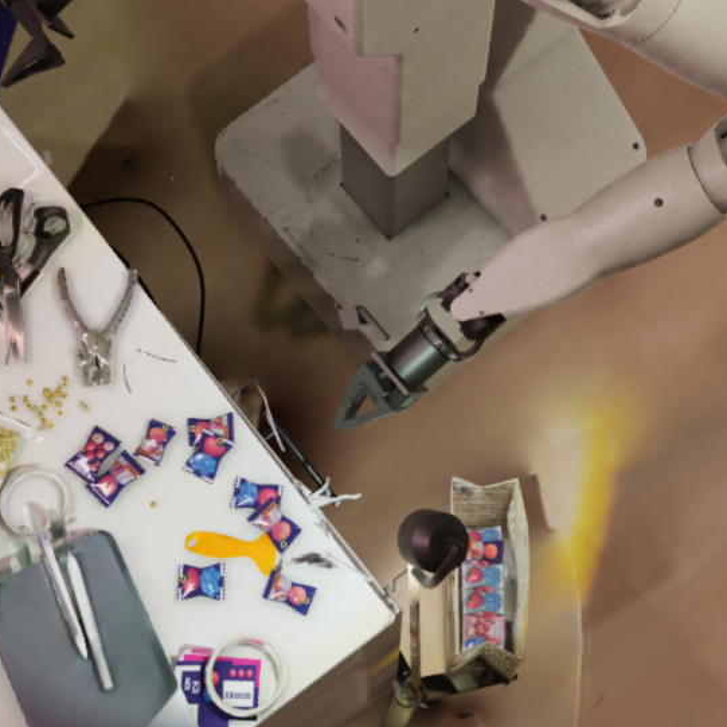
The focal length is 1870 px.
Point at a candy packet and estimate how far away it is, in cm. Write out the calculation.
Position in the image: (208, 456)
Edges: (197, 476), (220, 434)
Apparent size = sqrt((220 - 197)**2 + (476 - 434)**2) = 48 px
Actual size ~ 5.8 cm
Distance from the camera = focal length * actual size / apparent size = 1870 * 5.8 / 48 = 226.0 cm
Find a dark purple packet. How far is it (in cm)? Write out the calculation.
Position in the image: (108, 495)
Edges: (95, 498), (135, 459)
Apparent size = sqrt((135 - 95)**2 + (498 - 459)**2) = 56 px
Actual size ~ 6.6 cm
Distance from the camera = focal length * actual size / apparent size = 1870 * 6.6 / 56 = 220.4 cm
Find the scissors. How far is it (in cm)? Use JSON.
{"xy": [11, 278], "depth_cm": 231.2}
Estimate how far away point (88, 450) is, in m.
2.24
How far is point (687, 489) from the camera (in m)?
2.98
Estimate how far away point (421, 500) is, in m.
2.98
